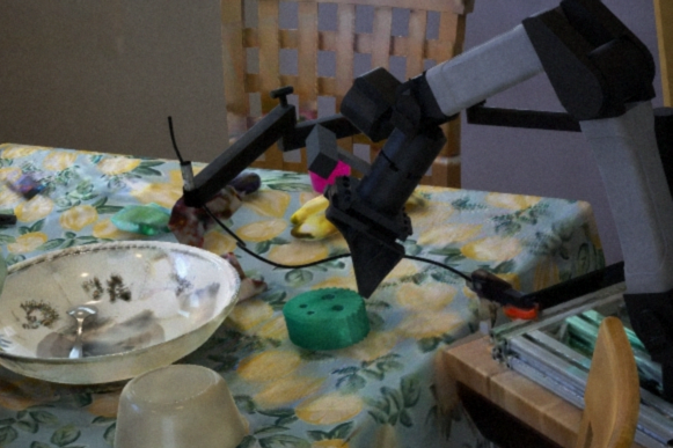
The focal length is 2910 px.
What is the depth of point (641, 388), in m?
3.09
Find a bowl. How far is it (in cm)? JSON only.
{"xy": [194, 413], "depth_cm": 312.6}
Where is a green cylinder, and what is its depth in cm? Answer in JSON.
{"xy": [339, 324], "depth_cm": 335.0}
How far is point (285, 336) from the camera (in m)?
3.41
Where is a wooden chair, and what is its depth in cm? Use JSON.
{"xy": [612, 371], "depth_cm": 280.8}
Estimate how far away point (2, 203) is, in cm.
390.1
